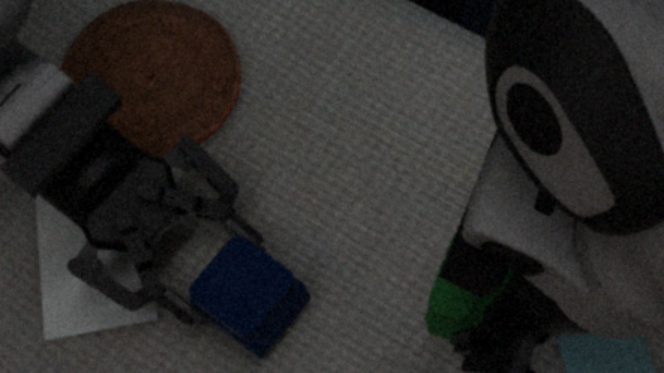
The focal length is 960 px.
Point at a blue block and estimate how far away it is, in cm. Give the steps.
Location: (257, 295)
Edge pixels: (209, 263), (287, 326)
Size in pixels = √((287 − 209)² + (326 − 263)²) = 100 px
Physical size ≈ 7.8 cm
Distance = focal length × physical size / size in pixels = 960 × 7.8 / 100 = 74.9 cm
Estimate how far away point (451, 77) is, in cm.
83.5
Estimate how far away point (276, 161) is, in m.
0.814
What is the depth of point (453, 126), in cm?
82.1
